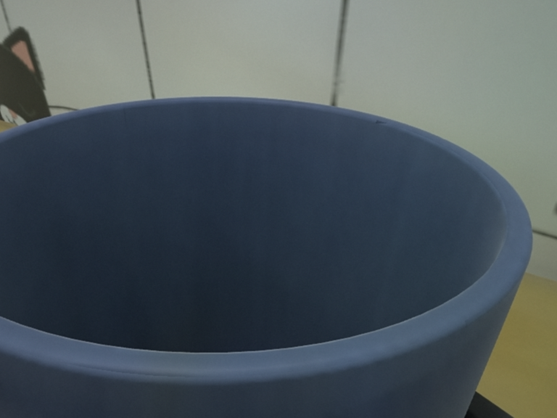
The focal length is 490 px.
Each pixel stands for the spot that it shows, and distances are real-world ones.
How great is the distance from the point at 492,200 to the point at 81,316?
8.9 cm

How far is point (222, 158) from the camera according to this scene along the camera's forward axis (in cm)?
12.0

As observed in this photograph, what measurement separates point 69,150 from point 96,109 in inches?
0.42

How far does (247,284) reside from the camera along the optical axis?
0.438 ft

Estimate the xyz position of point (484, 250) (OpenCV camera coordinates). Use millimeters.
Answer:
(30, 6, 74)

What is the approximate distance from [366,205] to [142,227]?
0.054 meters

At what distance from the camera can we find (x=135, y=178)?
0.114 metres

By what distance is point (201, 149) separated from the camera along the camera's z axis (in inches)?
4.64

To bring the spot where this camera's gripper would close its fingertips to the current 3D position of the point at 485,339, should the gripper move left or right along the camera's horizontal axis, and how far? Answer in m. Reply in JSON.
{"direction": "right", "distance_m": 0.034}

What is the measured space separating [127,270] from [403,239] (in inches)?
2.59

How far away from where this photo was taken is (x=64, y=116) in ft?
0.320

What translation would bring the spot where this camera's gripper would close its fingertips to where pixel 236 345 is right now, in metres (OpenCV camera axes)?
(0.000, 0.002, 0.032)

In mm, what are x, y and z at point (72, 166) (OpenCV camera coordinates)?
(-43, -9, 101)

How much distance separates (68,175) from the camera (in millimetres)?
101

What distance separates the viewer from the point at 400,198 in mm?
103

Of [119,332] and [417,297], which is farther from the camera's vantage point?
[119,332]

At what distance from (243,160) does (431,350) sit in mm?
82

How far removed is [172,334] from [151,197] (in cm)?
4.1

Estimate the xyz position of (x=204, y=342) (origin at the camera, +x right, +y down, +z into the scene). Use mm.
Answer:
(-21, 38, 140)

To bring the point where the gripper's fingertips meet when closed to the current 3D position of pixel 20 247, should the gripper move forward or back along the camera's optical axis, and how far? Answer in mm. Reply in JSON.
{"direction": "back", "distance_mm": 17}

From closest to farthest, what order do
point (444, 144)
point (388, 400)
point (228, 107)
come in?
point (388, 400), point (444, 144), point (228, 107)

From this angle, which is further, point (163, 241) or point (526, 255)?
point (163, 241)

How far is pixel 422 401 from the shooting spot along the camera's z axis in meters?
0.049

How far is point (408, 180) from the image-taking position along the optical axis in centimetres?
10.0

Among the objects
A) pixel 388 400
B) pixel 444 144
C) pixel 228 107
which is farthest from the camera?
pixel 228 107

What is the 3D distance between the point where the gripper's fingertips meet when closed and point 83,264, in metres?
0.041

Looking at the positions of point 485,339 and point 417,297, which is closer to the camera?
point 485,339
